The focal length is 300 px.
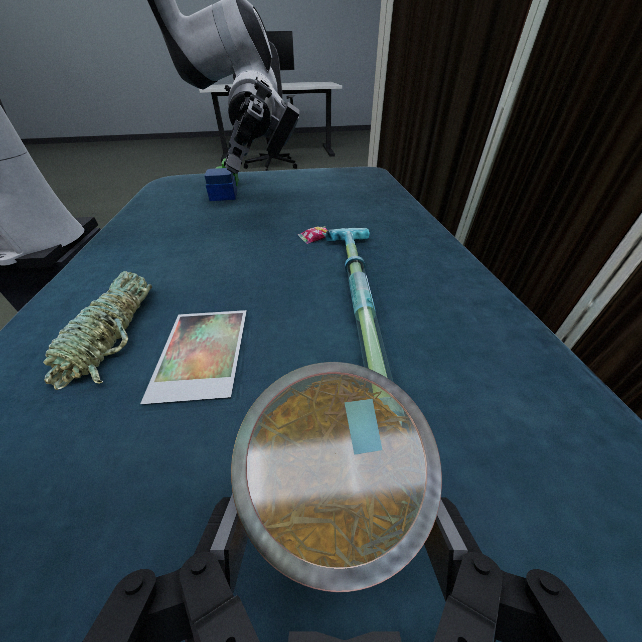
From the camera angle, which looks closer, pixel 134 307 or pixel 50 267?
pixel 134 307

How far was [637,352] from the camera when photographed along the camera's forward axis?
2.255ft

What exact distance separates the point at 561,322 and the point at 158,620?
41.13 inches

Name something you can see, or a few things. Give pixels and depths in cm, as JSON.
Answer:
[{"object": "blue block", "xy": [215, 180], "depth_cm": 70.2}, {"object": "photo card", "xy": [194, 359], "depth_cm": 34.4}]

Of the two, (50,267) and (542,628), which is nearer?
(542,628)

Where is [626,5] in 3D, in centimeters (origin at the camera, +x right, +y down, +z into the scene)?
(60.3, -62.1, 59.1)

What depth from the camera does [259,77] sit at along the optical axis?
46.8cm

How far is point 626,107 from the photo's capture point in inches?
24.36

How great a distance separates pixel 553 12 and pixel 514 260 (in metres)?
0.594

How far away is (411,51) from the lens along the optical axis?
98.9cm

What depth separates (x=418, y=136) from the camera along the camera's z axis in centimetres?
109.6

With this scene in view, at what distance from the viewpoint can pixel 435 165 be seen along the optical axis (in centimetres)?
110.0

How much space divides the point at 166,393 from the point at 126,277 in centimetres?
19.0

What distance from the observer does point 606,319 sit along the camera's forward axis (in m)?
0.733

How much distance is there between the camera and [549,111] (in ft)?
2.511

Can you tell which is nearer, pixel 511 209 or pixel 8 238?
pixel 8 238

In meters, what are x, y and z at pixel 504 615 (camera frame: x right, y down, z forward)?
(0.058, 0.093, 0.095)

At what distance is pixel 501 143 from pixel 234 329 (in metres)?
1.015
